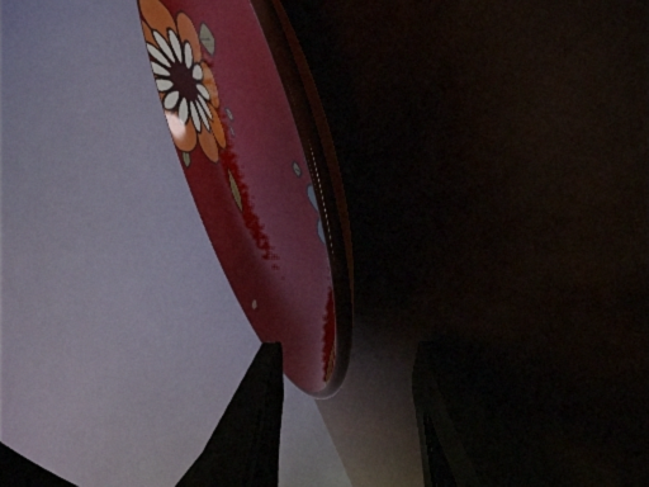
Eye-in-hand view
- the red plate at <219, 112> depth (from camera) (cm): 18
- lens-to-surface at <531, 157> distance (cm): 7
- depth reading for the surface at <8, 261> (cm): 29
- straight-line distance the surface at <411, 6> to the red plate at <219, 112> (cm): 12
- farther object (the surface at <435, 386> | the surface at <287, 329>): surface at <287, 329>
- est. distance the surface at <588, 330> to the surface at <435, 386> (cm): 4
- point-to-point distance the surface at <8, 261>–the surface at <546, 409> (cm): 31
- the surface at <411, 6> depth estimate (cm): 8
